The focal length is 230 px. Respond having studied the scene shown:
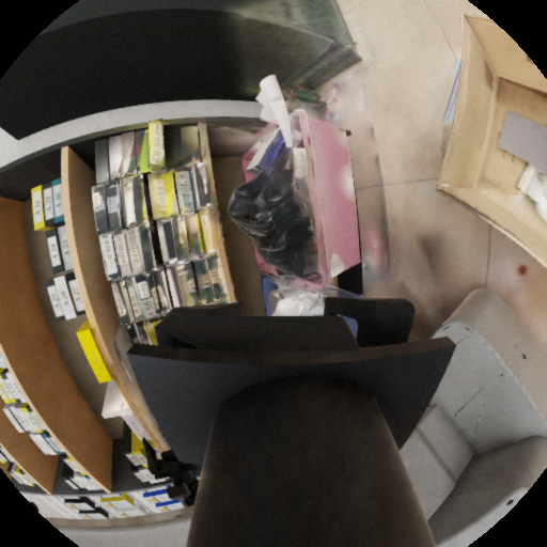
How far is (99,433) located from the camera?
1.918 feet

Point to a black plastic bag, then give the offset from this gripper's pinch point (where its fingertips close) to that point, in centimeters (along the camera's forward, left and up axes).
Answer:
[258, 200], offset (27.8, 3.9, 16.9)

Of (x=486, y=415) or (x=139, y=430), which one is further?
(x=139, y=430)

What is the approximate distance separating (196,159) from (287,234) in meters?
0.259

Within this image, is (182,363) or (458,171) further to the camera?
(458,171)

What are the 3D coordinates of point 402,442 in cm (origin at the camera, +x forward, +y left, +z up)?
(7.2, -5.7, -7.5)

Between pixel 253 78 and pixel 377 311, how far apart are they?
33.01 inches

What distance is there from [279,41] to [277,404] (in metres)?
0.737

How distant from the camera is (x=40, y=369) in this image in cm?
39.5

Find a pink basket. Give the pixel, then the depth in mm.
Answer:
[329,203], 466 mm

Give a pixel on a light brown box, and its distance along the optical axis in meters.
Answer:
(484, 174), 0.320 meters

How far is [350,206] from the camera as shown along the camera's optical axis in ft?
1.669

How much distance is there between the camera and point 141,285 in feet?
1.394

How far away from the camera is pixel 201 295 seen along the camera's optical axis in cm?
49.6

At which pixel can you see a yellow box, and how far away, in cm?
[92, 354], 37.8 cm

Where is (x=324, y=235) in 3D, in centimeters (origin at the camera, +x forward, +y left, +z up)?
(44.7, -10.1, 7.5)

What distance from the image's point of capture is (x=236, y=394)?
0.058 m

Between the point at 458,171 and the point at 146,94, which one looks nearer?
the point at 458,171

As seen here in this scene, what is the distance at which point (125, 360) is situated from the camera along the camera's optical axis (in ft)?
1.188

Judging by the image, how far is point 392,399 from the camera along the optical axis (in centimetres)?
6.1

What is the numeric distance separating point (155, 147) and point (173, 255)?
0.740 feet
